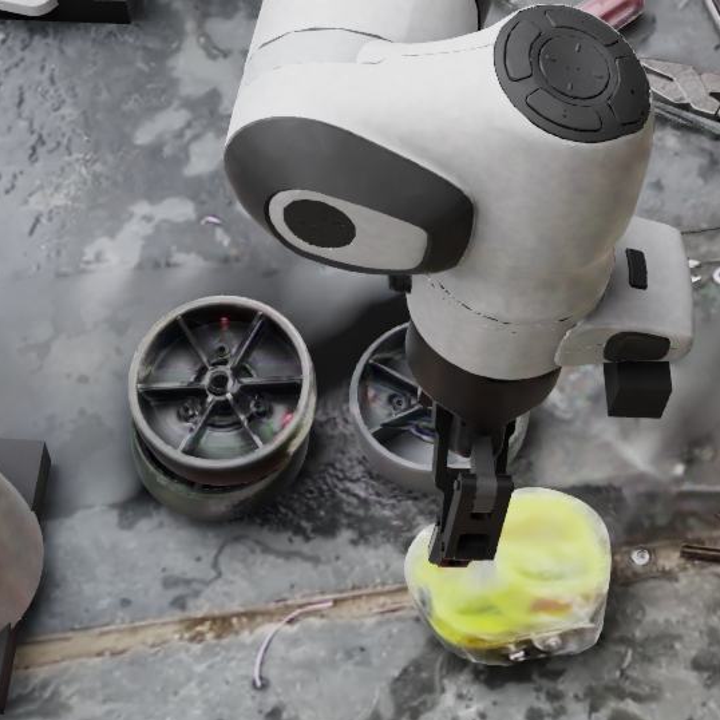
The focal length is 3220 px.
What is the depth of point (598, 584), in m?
1.834
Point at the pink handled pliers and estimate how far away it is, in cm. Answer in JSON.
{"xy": [672, 78], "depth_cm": 205.3}
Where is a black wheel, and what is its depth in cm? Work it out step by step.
Pixel: (234, 363)
Opposite edges: (181, 306), (265, 474)
Size in the image = sqrt((265 - 181)^2 + (474 - 306)^2) = 188 px
Real size: about 11.3 cm
Depth = focal length * real size / size in the image = 3220 * 11.3 / 188 = 193.5 cm
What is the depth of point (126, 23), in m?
2.116
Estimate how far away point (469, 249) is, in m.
1.387
